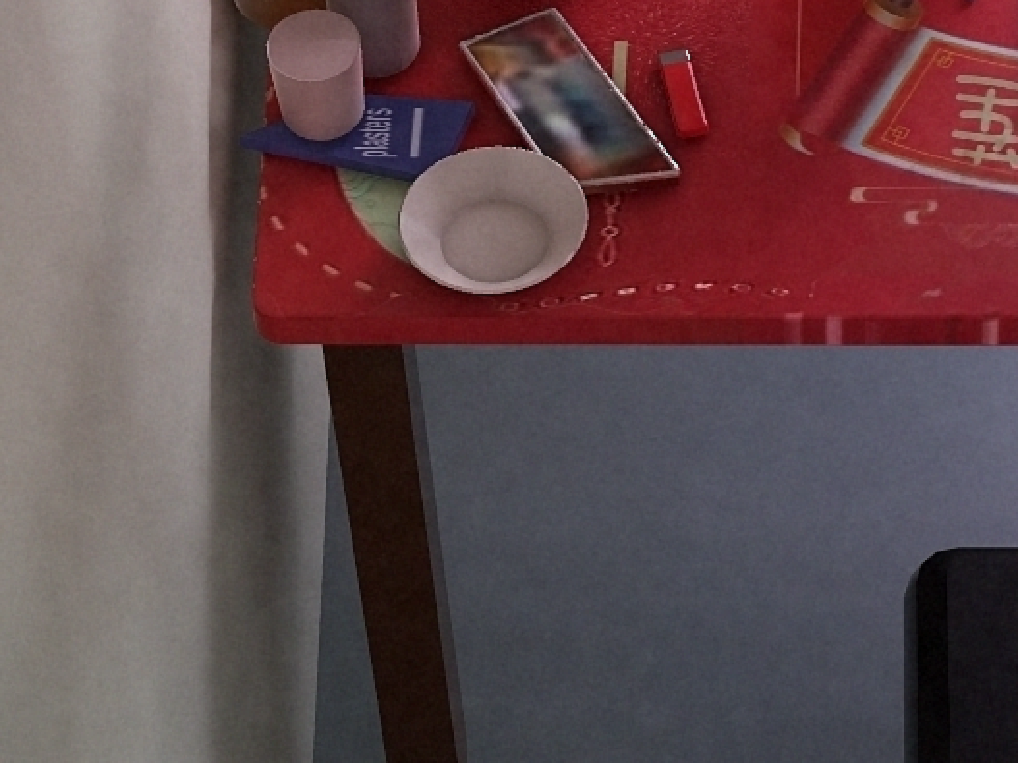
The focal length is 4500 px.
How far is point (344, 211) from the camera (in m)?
3.345
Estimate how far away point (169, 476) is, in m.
3.043
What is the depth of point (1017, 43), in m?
3.464
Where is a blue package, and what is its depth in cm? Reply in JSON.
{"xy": [408, 122], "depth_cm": 338.6}
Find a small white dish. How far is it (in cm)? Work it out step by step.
Pixel: (534, 199)
Opposite edges: (397, 220), (589, 220)
Apparent size = 589 - 397 = 192 px
Physical size ≈ 14.0 cm
Depth = focal length × physical size / apparent size = 4500 × 14.0 / 192 = 328.1 cm
